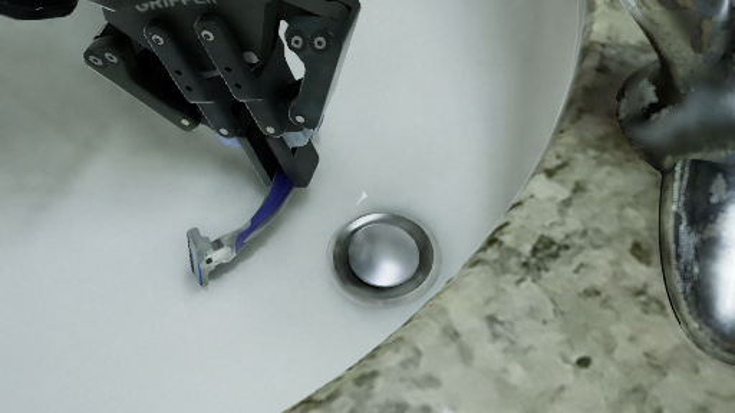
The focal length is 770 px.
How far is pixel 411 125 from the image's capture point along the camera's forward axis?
1.406 feet

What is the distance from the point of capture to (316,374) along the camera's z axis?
35.0 centimetres

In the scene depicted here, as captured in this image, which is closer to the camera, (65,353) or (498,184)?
(65,353)

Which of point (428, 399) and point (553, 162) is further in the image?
point (553, 162)

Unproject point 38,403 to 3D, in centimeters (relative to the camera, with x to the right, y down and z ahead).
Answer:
(-13.4, 8.0, 31.3)

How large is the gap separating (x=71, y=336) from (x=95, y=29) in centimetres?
17.4

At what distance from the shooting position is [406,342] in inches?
7.91

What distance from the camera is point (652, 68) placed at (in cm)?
24.5

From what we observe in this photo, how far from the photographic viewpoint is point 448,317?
0.205 meters

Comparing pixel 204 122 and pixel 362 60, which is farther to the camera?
pixel 362 60

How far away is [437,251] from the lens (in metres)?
0.392

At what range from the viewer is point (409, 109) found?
0.432 meters

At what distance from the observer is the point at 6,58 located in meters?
0.393

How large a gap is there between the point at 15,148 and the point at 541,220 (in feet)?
0.889

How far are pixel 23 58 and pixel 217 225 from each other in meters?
0.135

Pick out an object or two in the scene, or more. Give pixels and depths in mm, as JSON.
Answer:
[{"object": "razor", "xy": [228, 248], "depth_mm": 352}, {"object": "sink drain stopper", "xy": [366, 254], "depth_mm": 386}]

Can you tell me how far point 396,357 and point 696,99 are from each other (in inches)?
4.38

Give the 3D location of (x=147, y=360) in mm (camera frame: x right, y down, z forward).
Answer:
(-97, 68, 340)
